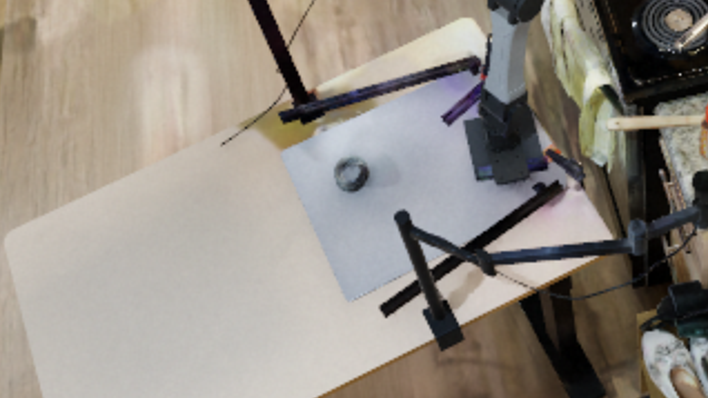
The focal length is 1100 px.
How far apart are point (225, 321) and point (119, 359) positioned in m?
0.206

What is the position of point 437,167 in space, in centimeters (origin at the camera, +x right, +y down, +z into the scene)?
(16.7, -6.2, 220.0)

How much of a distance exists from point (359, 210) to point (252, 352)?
0.339 m

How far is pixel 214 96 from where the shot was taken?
11.571 feet

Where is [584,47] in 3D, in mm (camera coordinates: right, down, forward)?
(478, -315, 2251)

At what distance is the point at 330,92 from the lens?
7.765ft

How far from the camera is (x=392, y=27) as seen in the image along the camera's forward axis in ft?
11.509

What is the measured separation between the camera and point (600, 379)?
2.759 metres

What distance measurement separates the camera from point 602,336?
281.4 centimetres

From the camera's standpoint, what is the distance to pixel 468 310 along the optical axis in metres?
2.030

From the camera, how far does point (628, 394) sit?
2720mm

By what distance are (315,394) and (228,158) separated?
0.569m

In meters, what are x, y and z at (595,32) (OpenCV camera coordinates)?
(0.512, -0.355, 2.292)

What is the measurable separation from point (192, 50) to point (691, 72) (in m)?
1.971

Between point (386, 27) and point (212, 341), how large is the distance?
165.1 centimetres

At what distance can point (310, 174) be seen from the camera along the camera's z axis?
226.0 centimetres

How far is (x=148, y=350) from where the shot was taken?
214.3 centimetres
